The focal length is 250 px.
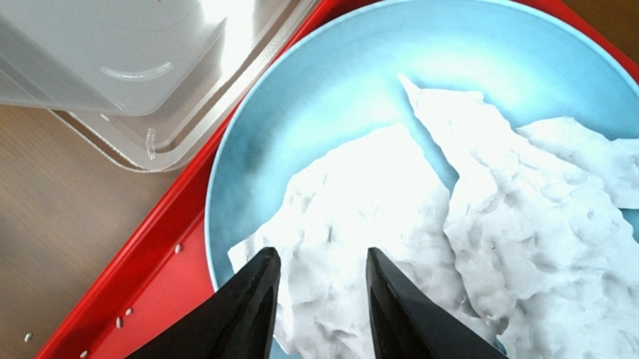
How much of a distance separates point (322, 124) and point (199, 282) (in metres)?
0.102

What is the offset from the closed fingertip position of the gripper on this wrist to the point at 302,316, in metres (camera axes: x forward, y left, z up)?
(0.018, 0.008, -0.030)

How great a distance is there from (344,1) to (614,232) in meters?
0.142

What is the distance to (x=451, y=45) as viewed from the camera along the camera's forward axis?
0.113 metres

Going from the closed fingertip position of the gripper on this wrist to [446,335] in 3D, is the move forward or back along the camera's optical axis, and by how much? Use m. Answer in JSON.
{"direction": "back", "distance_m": 0.046}

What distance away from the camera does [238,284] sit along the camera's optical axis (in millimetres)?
63

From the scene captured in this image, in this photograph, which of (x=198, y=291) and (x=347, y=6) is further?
(x=198, y=291)

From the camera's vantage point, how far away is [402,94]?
0.117 m

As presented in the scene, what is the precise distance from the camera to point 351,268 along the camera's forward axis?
113 millimetres

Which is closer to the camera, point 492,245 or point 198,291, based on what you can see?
point 492,245

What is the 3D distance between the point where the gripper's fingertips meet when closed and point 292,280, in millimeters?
25

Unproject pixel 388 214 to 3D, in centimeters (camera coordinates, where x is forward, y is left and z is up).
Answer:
(11.4, -3.1, -1.6)

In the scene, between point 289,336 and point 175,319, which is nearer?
point 289,336

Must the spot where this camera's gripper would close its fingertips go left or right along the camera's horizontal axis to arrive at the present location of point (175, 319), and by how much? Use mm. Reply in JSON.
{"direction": "left", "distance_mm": 76}

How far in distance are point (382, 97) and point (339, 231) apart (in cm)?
6.5

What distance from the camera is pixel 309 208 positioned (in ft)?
0.370

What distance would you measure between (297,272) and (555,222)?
106 millimetres

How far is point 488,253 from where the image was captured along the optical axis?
102 mm

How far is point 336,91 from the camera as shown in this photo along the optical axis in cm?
11.9

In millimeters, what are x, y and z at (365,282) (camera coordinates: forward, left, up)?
(113, -21, -46)

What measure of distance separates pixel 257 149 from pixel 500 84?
0.379ft

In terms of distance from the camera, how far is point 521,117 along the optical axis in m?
0.115

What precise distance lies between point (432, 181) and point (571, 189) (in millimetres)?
49

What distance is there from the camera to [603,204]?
0.097 metres

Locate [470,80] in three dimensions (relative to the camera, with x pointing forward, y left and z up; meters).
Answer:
(0.115, -0.069, 0.045)
